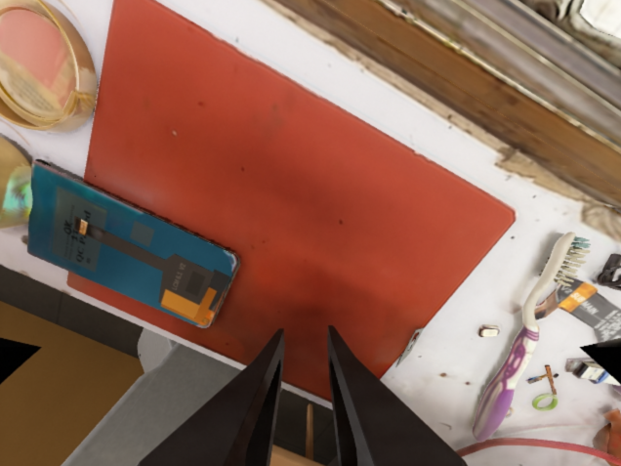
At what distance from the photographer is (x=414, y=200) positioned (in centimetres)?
12.2

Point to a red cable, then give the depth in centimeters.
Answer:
(534, 444), 16.2 centimeters

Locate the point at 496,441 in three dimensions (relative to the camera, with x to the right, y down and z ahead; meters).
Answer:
(0.159, 0.177, 0.172)

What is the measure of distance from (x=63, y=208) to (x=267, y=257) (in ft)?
0.432

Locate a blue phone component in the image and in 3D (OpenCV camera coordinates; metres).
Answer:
[95, 247], at (-0.144, 0.009, 0.135)

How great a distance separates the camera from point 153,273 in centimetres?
13.8

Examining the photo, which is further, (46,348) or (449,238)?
(46,348)

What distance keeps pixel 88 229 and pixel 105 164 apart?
44 millimetres

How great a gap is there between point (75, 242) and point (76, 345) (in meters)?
1.510

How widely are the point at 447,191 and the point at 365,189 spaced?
4.9 centimetres

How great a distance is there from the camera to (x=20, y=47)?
11.0cm

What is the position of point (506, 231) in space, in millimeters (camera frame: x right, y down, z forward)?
(122, -2, 124)

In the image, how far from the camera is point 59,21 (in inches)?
3.91

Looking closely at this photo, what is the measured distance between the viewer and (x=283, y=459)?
25.22 inches

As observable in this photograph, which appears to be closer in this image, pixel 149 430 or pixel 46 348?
pixel 149 430

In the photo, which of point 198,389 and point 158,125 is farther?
point 198,389

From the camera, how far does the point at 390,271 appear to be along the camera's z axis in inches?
5.36

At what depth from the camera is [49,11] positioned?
98 mm

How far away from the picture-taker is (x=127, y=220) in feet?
0.420
